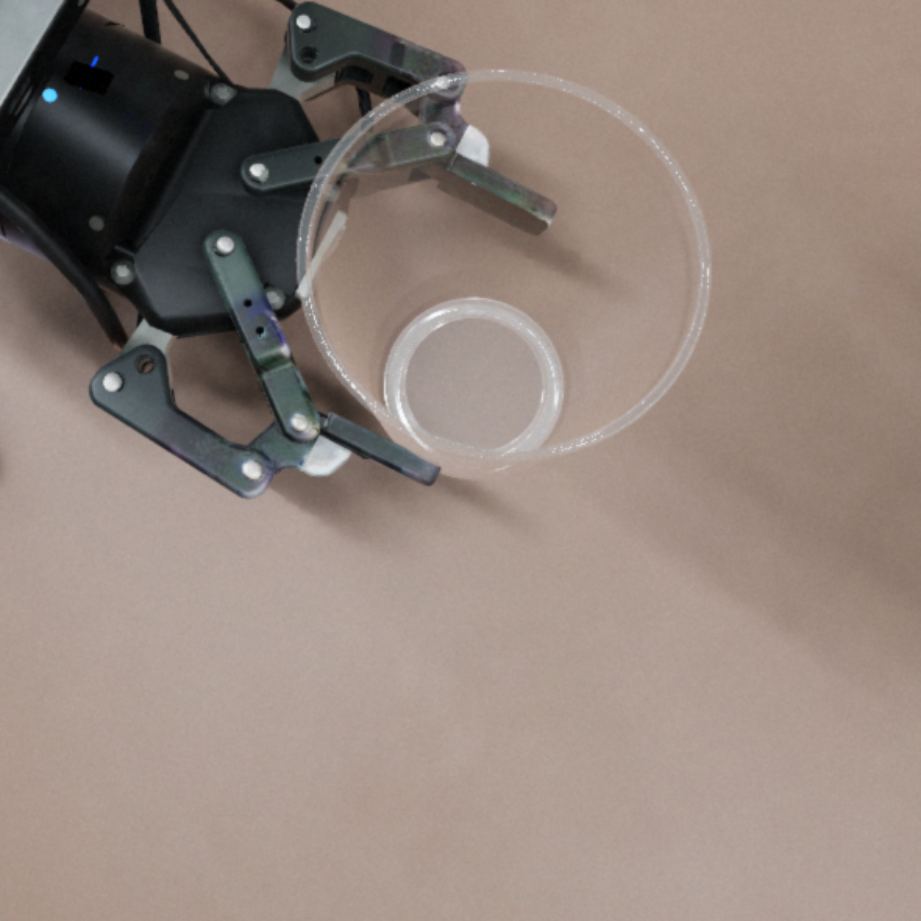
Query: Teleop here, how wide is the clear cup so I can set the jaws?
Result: Roughly 3.9 in.
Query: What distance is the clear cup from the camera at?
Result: I'd estimate 14.1 in.
